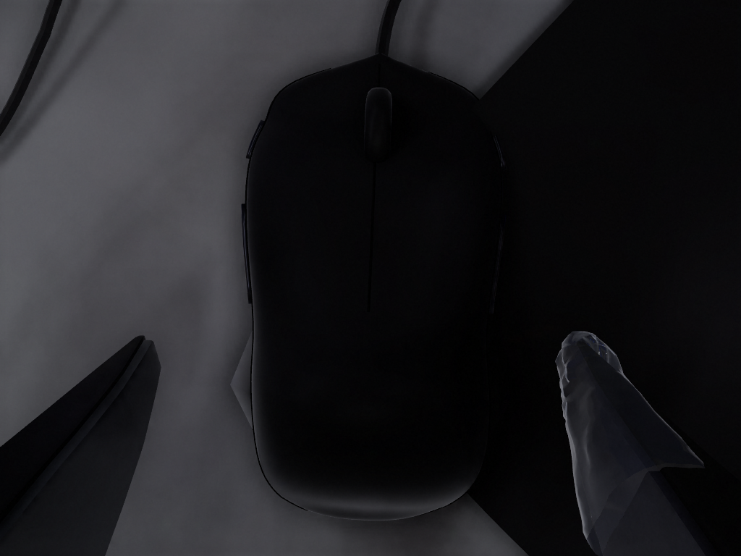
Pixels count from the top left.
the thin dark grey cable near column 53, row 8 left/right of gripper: left
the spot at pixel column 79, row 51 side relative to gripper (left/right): left
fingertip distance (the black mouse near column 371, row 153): 5 centimeters
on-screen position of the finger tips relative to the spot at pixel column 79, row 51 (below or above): below
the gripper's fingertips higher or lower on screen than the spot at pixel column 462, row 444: higher
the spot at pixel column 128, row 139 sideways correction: 7 centimeters to the left
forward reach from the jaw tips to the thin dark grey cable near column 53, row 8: 8 centimeters
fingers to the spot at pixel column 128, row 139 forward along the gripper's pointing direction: 7 centimeters
